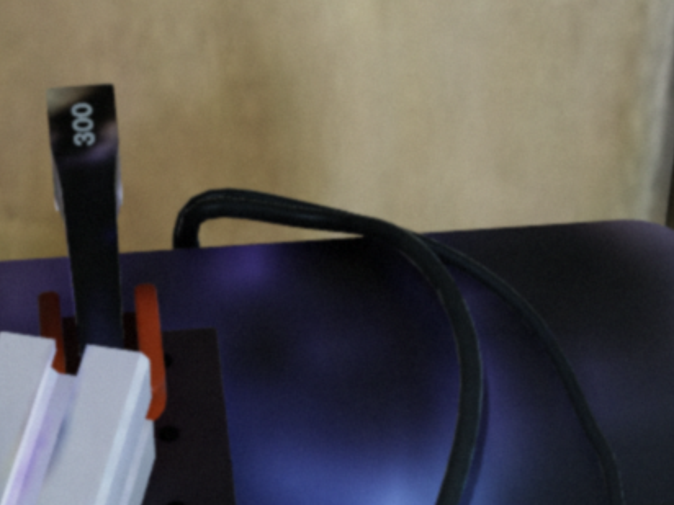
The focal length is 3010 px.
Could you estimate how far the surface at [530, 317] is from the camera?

I'd say 82.7 centimetres.

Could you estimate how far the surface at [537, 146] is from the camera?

I'd say 119.4 centimetres.

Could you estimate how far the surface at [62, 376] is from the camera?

I'd say 76.4 centimetres.

